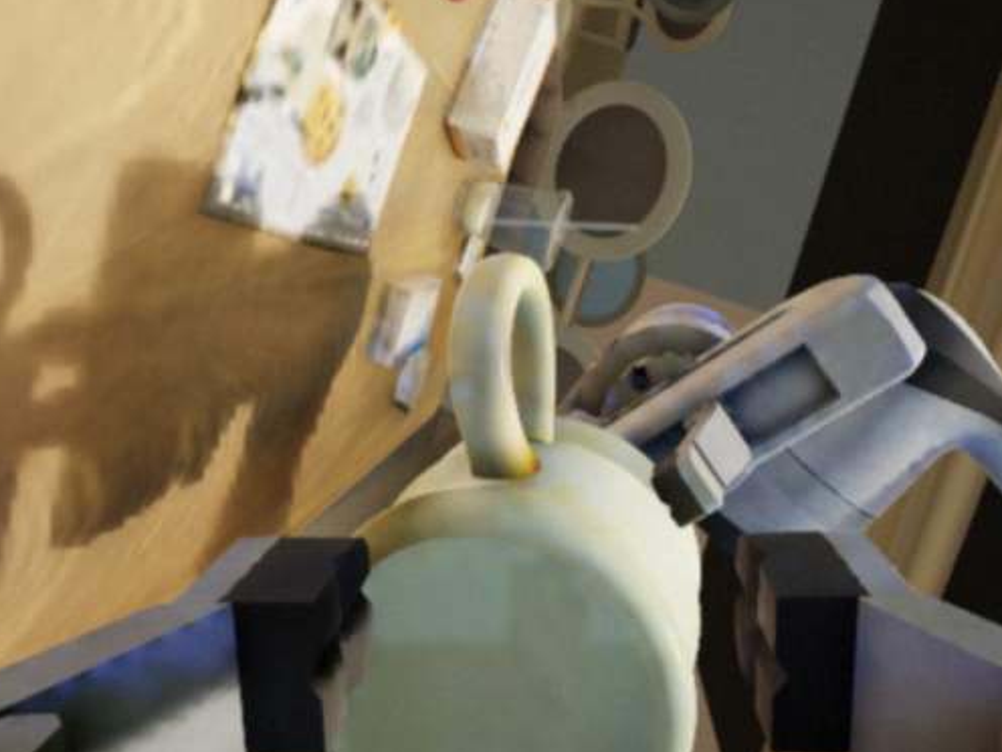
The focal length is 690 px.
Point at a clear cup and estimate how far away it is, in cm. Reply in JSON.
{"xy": [506, 215], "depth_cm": 74.1}
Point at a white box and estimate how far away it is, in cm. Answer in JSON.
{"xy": [512, 69], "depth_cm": 62.8}
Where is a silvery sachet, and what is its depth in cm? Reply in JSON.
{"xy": [419, 360], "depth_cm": 79.0}
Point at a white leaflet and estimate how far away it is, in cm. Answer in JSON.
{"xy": [267, 178], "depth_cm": 36.9}
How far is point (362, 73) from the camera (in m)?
0.435
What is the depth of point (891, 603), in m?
0.068
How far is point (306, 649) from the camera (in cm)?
7.0
